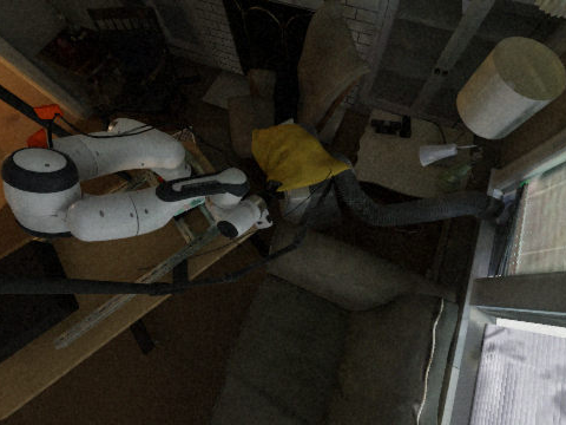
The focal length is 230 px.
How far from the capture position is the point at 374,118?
1500mm

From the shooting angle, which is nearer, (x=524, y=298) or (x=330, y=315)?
(x=524, y=298)

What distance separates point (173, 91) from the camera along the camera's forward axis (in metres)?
2.07

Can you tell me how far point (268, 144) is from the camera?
1.03 meters

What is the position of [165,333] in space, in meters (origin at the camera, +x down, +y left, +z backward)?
(0.889, 0.844, -1.761)

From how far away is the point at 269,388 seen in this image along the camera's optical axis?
1.20m

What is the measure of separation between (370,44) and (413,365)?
1.97m

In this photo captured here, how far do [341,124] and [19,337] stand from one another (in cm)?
239.5

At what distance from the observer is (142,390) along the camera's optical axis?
5.445ft

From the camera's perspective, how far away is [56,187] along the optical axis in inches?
18.65

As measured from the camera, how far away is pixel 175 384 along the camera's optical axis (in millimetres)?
1647

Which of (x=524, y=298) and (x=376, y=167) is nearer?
(x=524, y=298)

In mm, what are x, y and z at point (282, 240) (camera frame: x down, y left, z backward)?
(139, -10, -1170)

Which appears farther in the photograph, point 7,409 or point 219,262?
point 219,262

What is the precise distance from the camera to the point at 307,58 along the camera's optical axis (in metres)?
1.42

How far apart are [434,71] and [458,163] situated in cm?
74.1

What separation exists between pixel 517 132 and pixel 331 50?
4.133 feet
